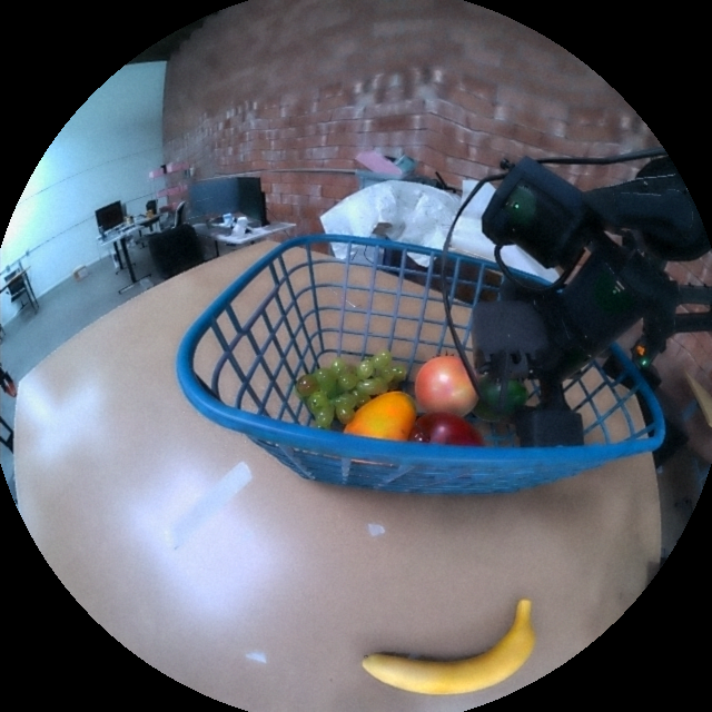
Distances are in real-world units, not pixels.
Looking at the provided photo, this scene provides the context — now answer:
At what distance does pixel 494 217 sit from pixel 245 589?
0.35m

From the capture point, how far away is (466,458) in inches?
3.02

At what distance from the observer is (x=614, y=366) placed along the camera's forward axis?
497 millimetres

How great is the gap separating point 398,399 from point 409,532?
5.20 inches

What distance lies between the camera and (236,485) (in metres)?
0.22

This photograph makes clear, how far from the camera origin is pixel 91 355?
1.036ft

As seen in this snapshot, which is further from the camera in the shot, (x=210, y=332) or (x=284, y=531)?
(x=210, y=332)

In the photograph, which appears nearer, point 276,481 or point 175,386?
point 276,481

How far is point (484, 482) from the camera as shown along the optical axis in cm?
14.6

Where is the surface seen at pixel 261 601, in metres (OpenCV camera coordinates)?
(-0.079, 0.207, 0.134)

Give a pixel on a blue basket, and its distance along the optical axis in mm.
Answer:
(463, 462), 76 mm

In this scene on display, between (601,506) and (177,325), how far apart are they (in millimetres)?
753

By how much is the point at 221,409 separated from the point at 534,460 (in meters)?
0.12

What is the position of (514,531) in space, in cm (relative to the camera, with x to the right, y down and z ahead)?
(16.7, 18.5, 18.9)

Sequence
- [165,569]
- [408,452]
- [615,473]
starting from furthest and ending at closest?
[615,473]
[165,569]
[408,452]

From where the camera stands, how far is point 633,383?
37.9 centimetres

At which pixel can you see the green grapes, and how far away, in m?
[315,393], 0.235 m

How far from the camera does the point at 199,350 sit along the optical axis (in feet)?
1.17

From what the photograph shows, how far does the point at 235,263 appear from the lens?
63.2cm
